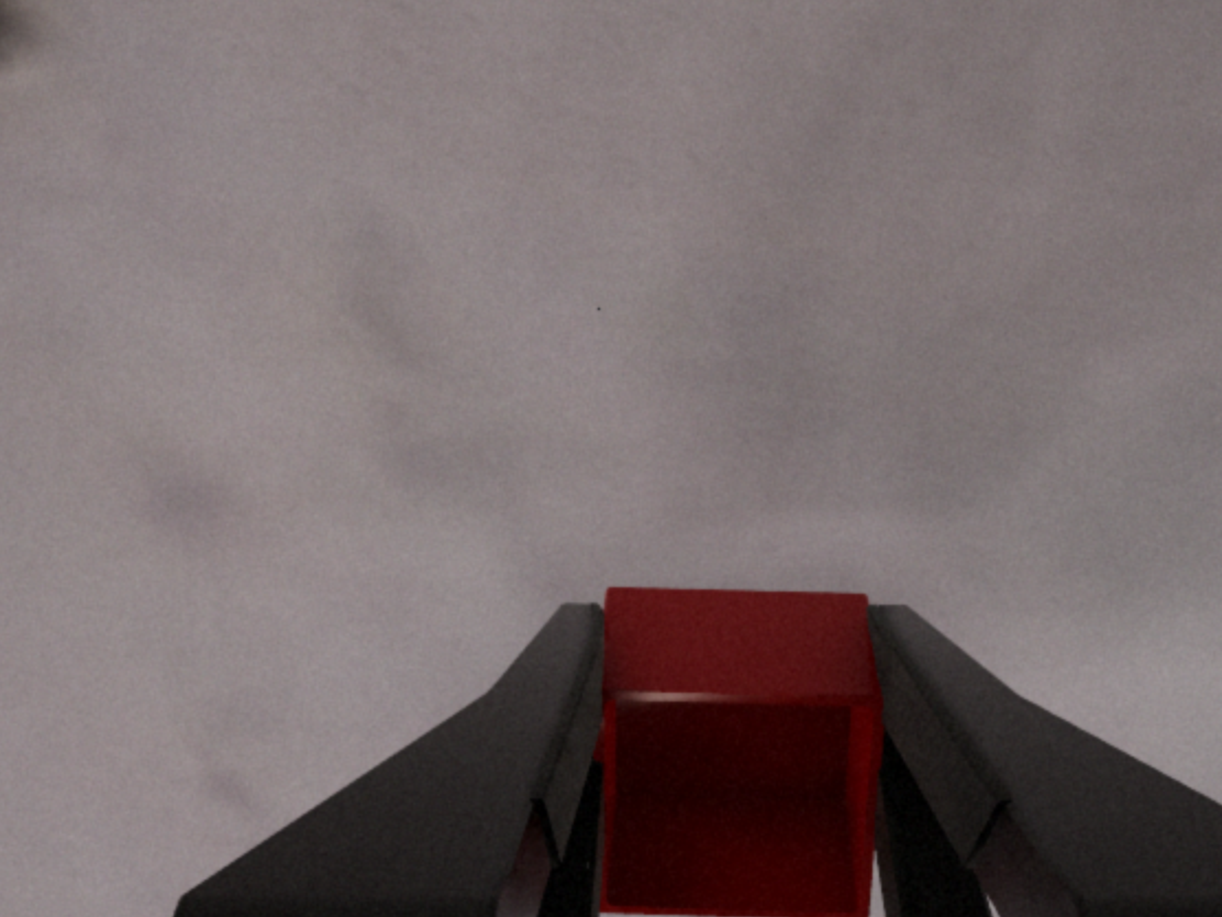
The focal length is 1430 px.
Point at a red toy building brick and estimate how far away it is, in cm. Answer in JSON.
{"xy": [746, 810], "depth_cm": 17.6}
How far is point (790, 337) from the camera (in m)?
0.18
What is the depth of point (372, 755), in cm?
21.9
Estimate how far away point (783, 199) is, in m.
0.17
